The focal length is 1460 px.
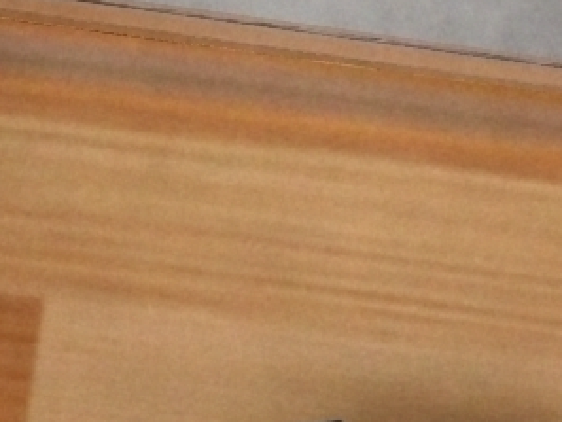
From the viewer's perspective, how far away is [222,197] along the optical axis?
0.241 meters

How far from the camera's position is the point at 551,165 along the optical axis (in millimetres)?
236

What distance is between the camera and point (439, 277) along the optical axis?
237 millimetres

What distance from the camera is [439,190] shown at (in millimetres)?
237

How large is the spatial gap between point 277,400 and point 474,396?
0.106ft

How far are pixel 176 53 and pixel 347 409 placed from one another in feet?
0.212

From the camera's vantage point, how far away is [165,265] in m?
0.242

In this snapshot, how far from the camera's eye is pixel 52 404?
0.244 m

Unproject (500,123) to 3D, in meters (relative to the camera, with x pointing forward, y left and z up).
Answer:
(0.237, -0.036, 0.014)

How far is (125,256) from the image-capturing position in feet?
0.796

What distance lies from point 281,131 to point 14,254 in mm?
48

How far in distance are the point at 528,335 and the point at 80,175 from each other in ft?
0.256

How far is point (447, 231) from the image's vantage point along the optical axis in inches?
9.34

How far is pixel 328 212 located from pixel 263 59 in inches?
1.07

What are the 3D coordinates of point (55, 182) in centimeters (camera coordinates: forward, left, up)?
(24.4, 3.7, 0.5)

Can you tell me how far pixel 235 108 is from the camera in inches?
9.49

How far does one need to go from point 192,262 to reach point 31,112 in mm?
36

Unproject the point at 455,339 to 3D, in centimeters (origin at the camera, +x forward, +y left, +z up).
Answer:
(23.7, -2.8, -2.1)
